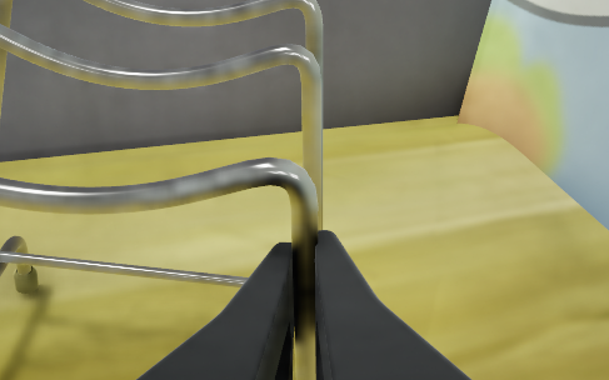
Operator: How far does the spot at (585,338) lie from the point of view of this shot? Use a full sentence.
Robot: Seen from the camera, the spot at (585,338) lies at a depth of 264 millimeters.
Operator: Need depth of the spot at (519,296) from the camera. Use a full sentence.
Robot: From the lens, the spot at (519,296) is about 280 millimeters away.
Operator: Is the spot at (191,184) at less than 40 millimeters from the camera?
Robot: No
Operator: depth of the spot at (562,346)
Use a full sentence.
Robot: The camera sees the spot at (562,346) at a depth of 259 millimeters.
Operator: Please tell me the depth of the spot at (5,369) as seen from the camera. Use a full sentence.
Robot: The spot at (5,369) is at a depth of 226 millimeters.
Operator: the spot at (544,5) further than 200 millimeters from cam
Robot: Yes
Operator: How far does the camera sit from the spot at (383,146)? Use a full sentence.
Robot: Seen from the camera, the spot at (383,146) lies at a depth of 371 millimeters.
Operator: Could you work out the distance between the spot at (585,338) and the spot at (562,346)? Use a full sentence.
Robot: Between the spot at (585,338) and the spot at (562,346), the distance is 13 millimeters.
